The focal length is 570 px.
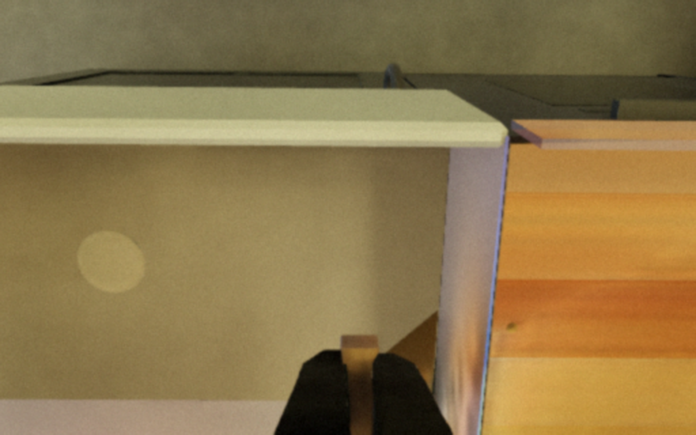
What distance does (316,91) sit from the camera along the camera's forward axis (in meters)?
0.262

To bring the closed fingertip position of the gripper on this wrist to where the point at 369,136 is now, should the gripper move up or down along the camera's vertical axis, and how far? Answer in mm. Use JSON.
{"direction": "up", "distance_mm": 73}

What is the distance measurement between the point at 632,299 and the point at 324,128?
12.1 cm

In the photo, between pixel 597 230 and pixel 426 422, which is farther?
pixel 597 230

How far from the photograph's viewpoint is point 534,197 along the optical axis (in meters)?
0.186

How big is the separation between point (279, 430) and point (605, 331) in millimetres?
129

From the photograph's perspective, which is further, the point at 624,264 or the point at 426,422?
the point at 624,264

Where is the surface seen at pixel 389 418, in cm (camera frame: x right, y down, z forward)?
(1.0, 4.6, 13.2)

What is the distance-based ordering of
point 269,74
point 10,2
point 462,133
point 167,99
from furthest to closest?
point 10,2
point 269,74
point 167,99
point 462,133

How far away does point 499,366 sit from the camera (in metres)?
0.205

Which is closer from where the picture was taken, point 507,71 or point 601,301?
point 601,301

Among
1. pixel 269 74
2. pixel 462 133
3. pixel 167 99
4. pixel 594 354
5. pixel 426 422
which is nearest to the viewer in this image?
pixel 426 422

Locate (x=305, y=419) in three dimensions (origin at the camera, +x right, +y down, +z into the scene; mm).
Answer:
(-10, 46, 131)

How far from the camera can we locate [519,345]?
0.665 feet

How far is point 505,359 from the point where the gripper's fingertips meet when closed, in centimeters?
6.7

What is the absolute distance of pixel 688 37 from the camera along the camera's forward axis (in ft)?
2.252

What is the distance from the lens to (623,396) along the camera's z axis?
0.210 meters

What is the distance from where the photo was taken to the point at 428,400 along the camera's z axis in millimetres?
138

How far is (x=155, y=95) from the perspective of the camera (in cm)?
24.0

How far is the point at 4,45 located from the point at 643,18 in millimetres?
761

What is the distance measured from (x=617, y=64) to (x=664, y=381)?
58.6cm

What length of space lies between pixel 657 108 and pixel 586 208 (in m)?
0.186

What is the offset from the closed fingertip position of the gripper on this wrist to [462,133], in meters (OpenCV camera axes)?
(0.033, -0.074, 0.017)

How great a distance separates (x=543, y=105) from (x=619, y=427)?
0.792ft

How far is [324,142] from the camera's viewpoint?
181 millimetres

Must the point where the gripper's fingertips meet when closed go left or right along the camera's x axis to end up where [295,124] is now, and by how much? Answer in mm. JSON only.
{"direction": "left", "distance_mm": 20}

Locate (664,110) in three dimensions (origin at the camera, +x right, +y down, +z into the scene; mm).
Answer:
(183, -62, 331)
